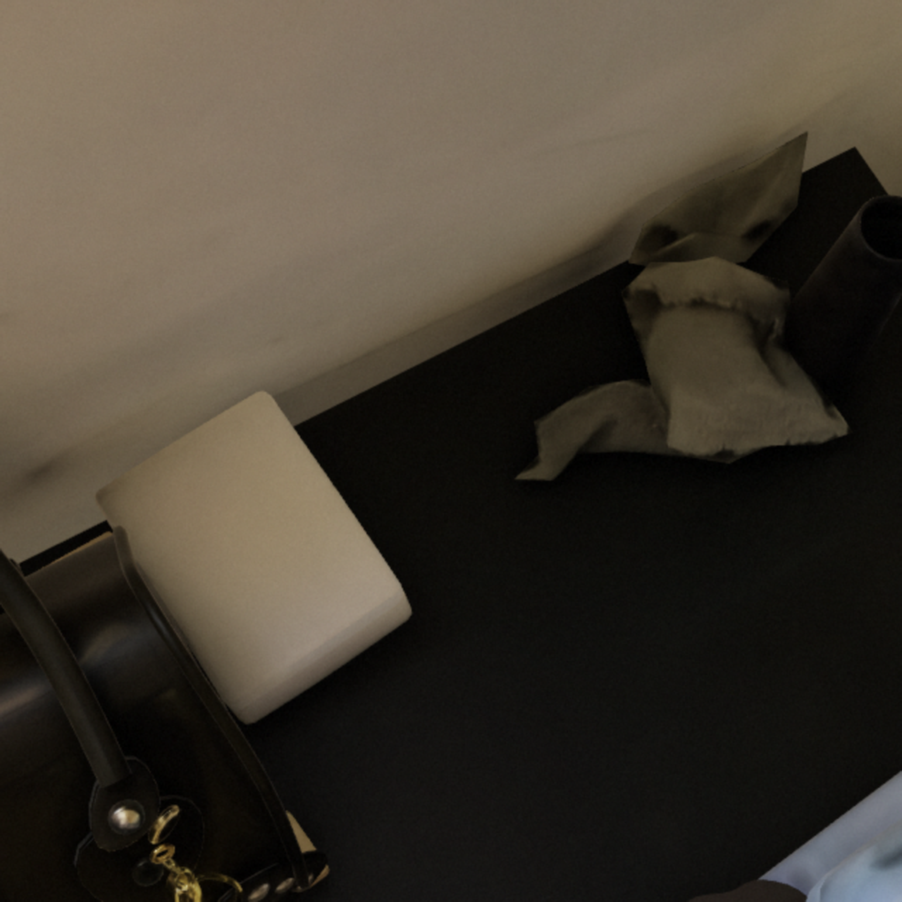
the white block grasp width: 9.5cm
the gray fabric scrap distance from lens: 89.4cm
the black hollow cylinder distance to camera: 82.9cm
